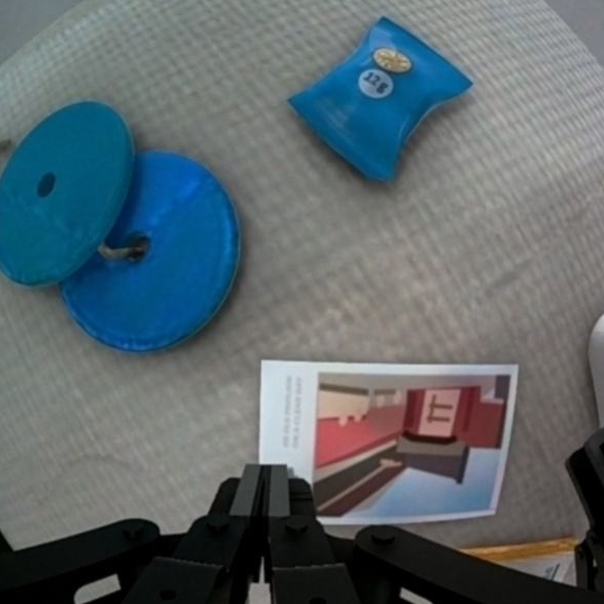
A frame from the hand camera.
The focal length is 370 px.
Q1. Give the depth of the blue snack packet seen at (390, 75) relative to the camera.
A1. 167 millimetres

Q2. At what distance from the camera does the teal disc seen at (72, 151) appear?
A2. 174 millimetres

Q3. How far off is the postcard seen at (354, 457) from whoever took this picture?
A3. 184 millimetres

Q4. Tell me the distance from the camera to the point at (373, 578).
A4. 60 millimetres

Q5. In this picture, how far from the camera is the point at (390, 89)?
A5. 167 millimetres

Q6. Depth order question: does the point at (266, 488) come after the point at (402, 367) going away from the camera? (yes/no)
A6. no

